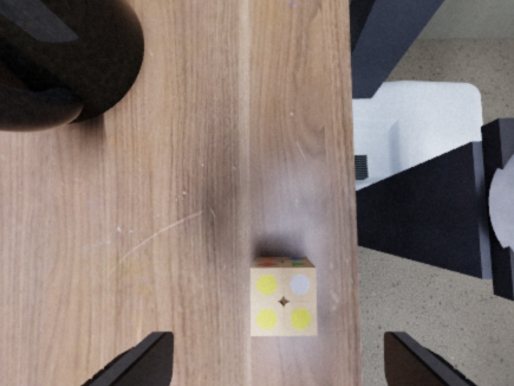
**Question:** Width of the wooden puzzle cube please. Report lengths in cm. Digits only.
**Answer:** 4.9

